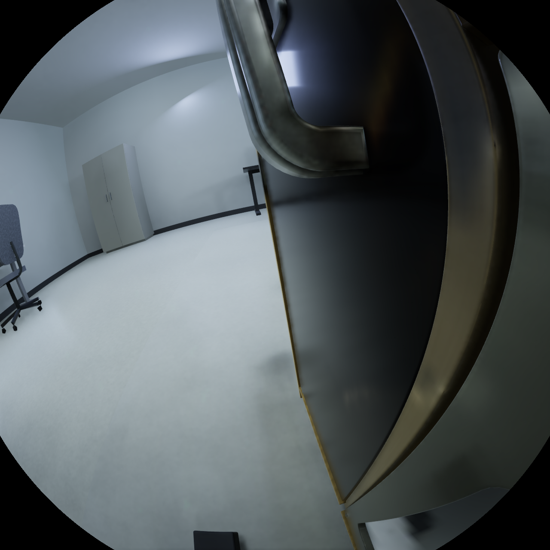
Input: Which sits in front relative to the camera, the point at (282, 170) or the point at (419, 171)?
Output: the point at (419, 171)
Input: Work out how far the point at (84, 344) is from the camera's viewpoint.
Output: Approximately 28.4 inches.
Input: The point at (492, 290): more than 3 inches from the lens or not?
Output: no
Input: Find the real distance, not the image one, between the point at (419, 171) and the point at (247, 362).
Output: My estimate is 24.0 inches.
Input: What's the distance to the point at (270, 387) from the camera position?
Output: The point at (270, 387) sits about 19.0 inches away.
Input: Find the depth of the point at (247, 362).
Output: The point at (247, 362) sits about 22.7 inches away.
Input: For this image, determine the depth of the point at (321, 93).
Output: The depth is 2.5 inches.
